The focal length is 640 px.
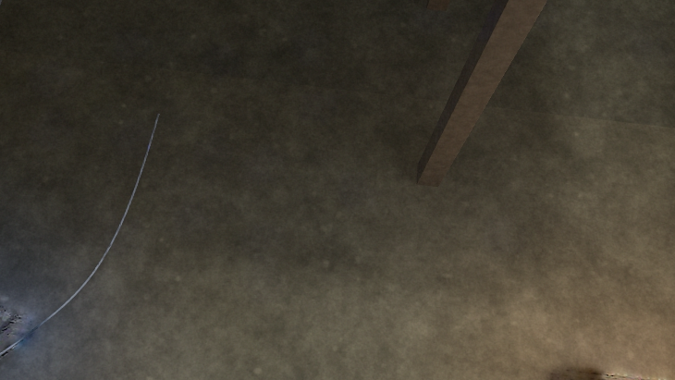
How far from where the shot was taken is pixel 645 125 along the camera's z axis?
4.147ft

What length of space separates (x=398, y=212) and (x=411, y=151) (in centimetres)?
12.4

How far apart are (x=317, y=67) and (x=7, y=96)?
58.9 cm

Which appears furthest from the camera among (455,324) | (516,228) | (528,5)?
(516,228)

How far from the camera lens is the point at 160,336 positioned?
102.8cm

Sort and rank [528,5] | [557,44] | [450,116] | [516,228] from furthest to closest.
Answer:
[557,44], [516,228], [450,116], [528,5]

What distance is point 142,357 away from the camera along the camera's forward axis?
39.85 inches

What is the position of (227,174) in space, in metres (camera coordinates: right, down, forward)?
(-0.198, -0.028, 1.152)

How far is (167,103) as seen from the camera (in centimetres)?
119.8

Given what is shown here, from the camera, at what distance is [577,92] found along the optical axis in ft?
4.201

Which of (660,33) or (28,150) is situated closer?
(28,150)

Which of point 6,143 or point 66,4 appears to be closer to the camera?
point 6,143

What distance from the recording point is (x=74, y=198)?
1108mm

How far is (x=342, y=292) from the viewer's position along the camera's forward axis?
108.4cm

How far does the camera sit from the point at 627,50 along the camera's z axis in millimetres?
1329

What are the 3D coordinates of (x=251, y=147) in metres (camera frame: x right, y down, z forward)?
(-0.159, -0.078, 1.176)

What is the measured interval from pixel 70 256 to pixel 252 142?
378mm

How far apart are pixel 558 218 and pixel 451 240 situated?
7.82 inches

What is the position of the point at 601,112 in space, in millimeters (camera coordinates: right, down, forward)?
(500, -147, 1267)

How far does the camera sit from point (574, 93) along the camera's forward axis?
1.279 metres

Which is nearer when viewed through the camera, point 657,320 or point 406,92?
point 657,320

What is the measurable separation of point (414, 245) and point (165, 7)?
2.240 ft

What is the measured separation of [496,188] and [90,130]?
750 millimetres
